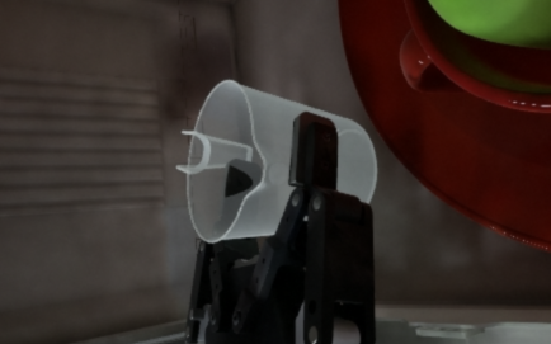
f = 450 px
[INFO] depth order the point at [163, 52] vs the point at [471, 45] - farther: the point at [163, 52]
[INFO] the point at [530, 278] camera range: 182 mm
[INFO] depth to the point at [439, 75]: 155 mm
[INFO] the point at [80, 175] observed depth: 336 mm
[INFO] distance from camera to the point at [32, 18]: 344 mm
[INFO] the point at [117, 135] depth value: 356 mm
